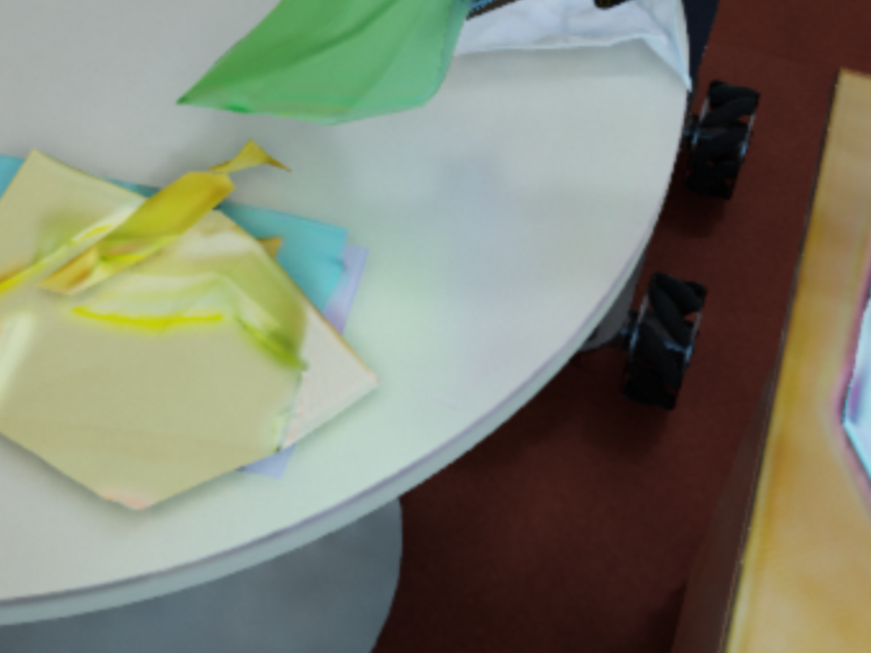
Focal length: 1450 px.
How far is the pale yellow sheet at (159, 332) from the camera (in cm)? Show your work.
Actual size ≈ 16.1 cm
Edge pixels: (74, 479), (227, 217)
Apparent size = sqrt((227 - 74)^2 + (479 - 217)^2) = 303 px
Depth = focal length * actual size / apparent size = 1450 * 16.1 / 303 = 77.0 cm
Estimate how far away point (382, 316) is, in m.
0.763
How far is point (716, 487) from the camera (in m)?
1.538
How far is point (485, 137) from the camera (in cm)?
85.5
